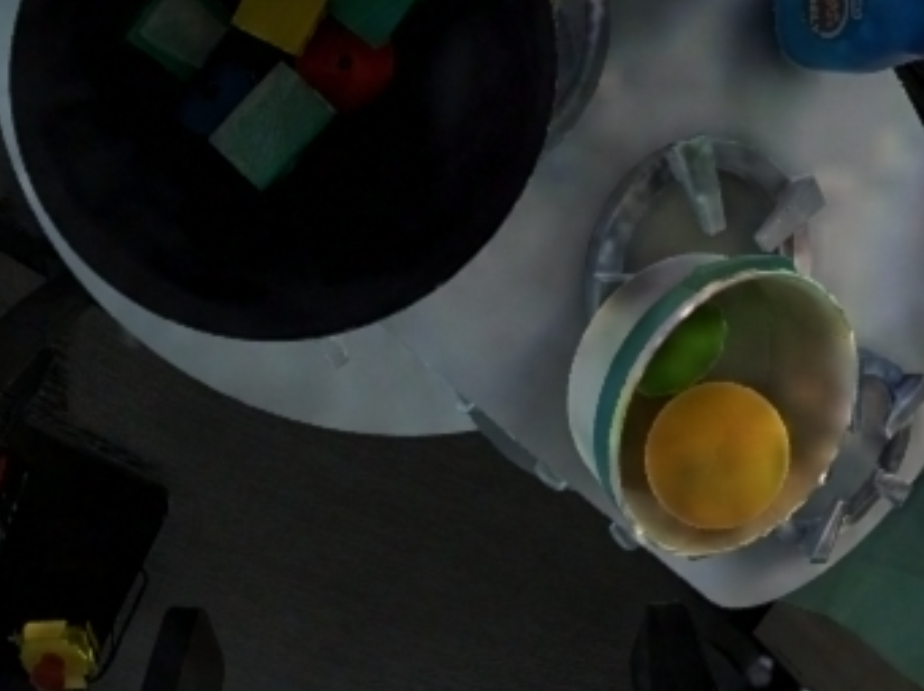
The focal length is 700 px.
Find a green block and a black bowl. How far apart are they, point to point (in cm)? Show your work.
Green block: pixel (285, 134), depth: about 22.6 cm
Black bowl: pixel (177, 193), depth: about 24.9 cm
Offset across the image: about 4.9 cm
Depth offset = 24.9 - 22.6 = 2.3 cm
Distance = sqrt(offset across the image^2 + depth offset^2) = sqrt(4.9^2 + 2.3^2) = 5.4 cm
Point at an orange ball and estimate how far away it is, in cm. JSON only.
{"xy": [738, 437], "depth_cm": 25.4}
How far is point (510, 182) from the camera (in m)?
0.21
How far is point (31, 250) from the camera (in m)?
1.26
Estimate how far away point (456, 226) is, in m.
0.23
